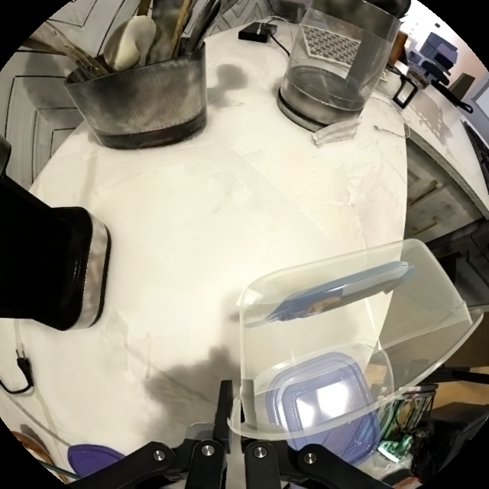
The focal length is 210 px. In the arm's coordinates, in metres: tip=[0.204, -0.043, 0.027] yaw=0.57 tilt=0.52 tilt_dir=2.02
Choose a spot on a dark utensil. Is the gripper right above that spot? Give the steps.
Dark utensil: pixel (195, 29)
Spot straight below the gripper: (233, 347)
Gap right in the image ≈ -0.058 m
Gap up in the image ≈ 0.336 m
Image right, in the arm's axes = (cos(yaw), sin(yaw)) = (cos(0.57), sin(0.57)) = (0.842, 0.540)
Image up, in the arm's axes = (-sin(yaw), cos(yaw)) = (-0.540, 0.842)
Move = gap right * image right + gap up * image up = -0.058 * (0.842, 0.540) + 0.336 * (-0.540, 0.842) = (-0.230, 0.252) m
Goal = tip + move = (0.204, -0.043) + (-0.230, 0.252) = (-0.026, 0.209) m
Length of the move = sqrt((-0.230)^2 + 0.252^2) = 0.341 m
Lined up (within 0.02 m)? 0.341 >= 0.02, so no
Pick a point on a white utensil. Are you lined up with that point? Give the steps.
White utensil: pixel (127, 52)
Spot straight below the gripper: (233, 347)
Gap right in the image ≈ -0.125 m
Gap up in the image ≈ 0.283 m
Image right, in the arm's axes = (cos(yaw), sin(yaw)) = (cos(0.57), sin(0.57)) = (0.842, 0.540)
Image up, in the arm's axes = (-sin(yaw), cos(yaw)) = (-0.540, 0.842)
Move = gap right * image right + gap up * image up = -0.125 * (0.842, 0.540) + 0.283 * (-0.540, 0.842) = (-0.258, 0.171) m
Goal = tip + move = (0.204, -0.043) + (-0.258, 0.171) = (-0.054, 0.128) m
Length of the move = sqrt((-0.258)^2 + 0.171^2) = 0.310 m
Lined up (within 0.02 m)? 0.310 >= 0.02, so no
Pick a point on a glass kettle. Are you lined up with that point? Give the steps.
Glass kettle: pixel (341, 63)
Spot straight below the gripper: (233, 347)
Gap right in the image ≈ 0.126 m
Gap up in the image ≈ 0.319 m
Image right, in the arm's axes = (cos(yaw), sin(yaw)) = (cos(0.57), sin(0.57)) = (0.842, 0.540)
Image up, in the arm's axes = (-sin(yaw), cos(yaw)) = (-0.540, 0.842)
Move = gap right * image right + gap up * image up = 0.126 * (0.842, 0.540) + 0.319 * (-0.540, 0.842) = (-0.066, 0.337) m
Goal = tip + move = (0.204, -0.043) + (-0.066, 0.337) = (0.138, 0.294) m
Length of the move = sqrt((-0.066)^2 + 0.337^2) = 0.343 m
Lined up (within 0.02 m)? 0.343 >= 0.02, so no
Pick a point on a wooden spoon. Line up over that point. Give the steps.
Wooden spoon: pixel (89, 69)
Spot straight below the gripper: (233, 347)
Gap right in the image ≈ -0.193 m
Gap up in the image ≈ 0.299 m
Image right, in the arm's axes = (cos(yaw), sin(yaw)) = (cos(0.57), sin(0.57)) = (0.842, 0.540)
Image up, in the arm's axes = (-sin(yaw), cos(yaw)) = (-0.540, 0.842)
Move = gap right * image right + gap up * image up = -0.193 * (0.842, 0.540) + 0.299 * (-0.540, 0.842) = (-0.324, 0.148) m
Goal = tip + move = (0.204, -0.043) + (-0.324, 0.148) = (-0.120, 0.105) m
Length of the move = sqrt((-0.324)^2 + 0.148^2) = 0.356 m
Lined up before the move (within 0.02 m)? 0.356 >= 0.02, so no
